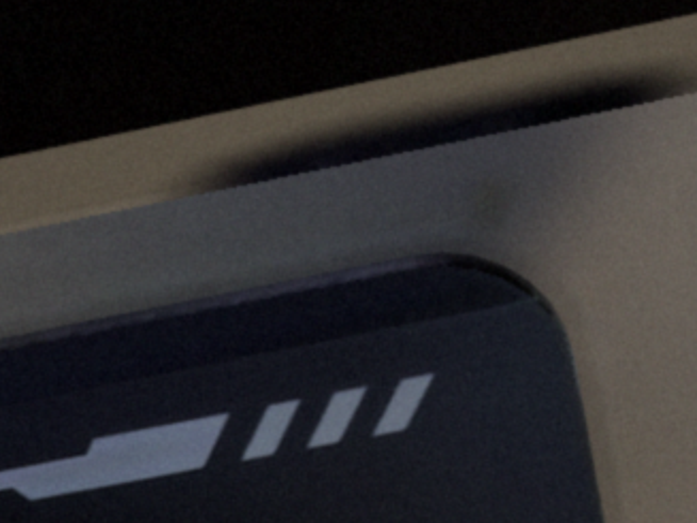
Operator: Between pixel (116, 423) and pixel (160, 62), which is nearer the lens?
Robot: pixel (116, 423)
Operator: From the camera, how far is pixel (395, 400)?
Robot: 19.7 centimeters
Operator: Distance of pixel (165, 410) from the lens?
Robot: 19.9 centimeters
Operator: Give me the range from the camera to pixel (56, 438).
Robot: 20.1 centimeters
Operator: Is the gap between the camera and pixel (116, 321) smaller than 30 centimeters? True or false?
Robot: true
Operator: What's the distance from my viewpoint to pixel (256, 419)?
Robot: 19.9 centimeters
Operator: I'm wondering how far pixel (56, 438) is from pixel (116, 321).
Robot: 1.8 centimeters
